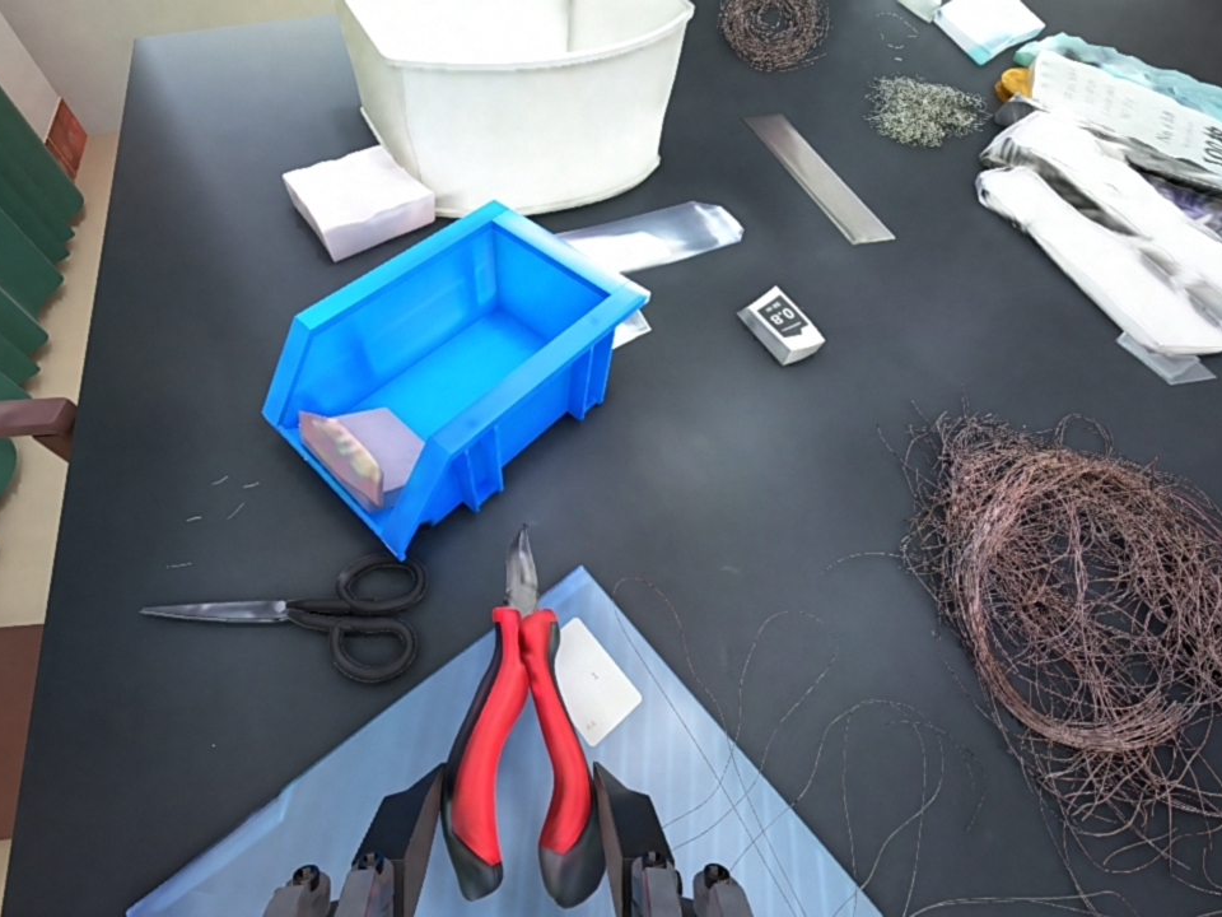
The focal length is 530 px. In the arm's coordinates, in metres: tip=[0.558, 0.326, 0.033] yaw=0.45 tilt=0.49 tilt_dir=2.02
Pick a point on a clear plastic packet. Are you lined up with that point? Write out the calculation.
Clear plastic packet: pixel (652, 238)
Where the gripper would land: (522, 772)
Error right in the image ≈ 0.102 m
Error up in the image ≈ 0.377 m
Image right, in the arm's axes = (cos(yaw), sin(yaw)) = (cos(0.45), sin(0.45)) = (0.900, 0.435)
Image up, in the arm's axes = (-sin(yaw), cos(yaw)) = (-0.435, 0.900)
Move = error right × image right + error up × image up = 0.102 × (0.900, 0.435) + 0.377 × (-0.435, 0.900) = (-0.072, 0.384) m
Target = tip + move = (0.558, 0.326) + (-0.072, 0.384) = (0.486, 0.710) m
Length of the move = √((-0.072)² + 0.384²) = 0.391 m
Lined up (within 0.02 m)? 0.391 ≥ 0.02, so no
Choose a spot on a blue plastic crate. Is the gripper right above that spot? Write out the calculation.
Blue plastic crate: pixel (479, 324)
Where the gripper would land: (522, 772)
Error right in the image ≈ -0.034 m
Error up in the image ≈ 0.276 m
Image right, in the arm's axes = (cos(yaw), sin(yaw)) = (cos(0.45), sin(0.45)) = (0.900, 0.435)
Image up, in the arm's axes = (-sin(yaw), cos(yaw)) = (-0.435, 0.900)
Move = error right × image right + error up × image up = -0.034 × (0.900, 0.435) + 0.276 × (-0.435, 0.900) = (-0.151, 0.234) m
Target = tip + move = (0.558, 0.326) + (-0.151, 0.234) = (0.407, 0.560) m
Length of the move = √((-0.151)² + 0.234²) = 0.278 m
Lined up (within 0.02 m)? 0.278 ≥ 0.02, so no
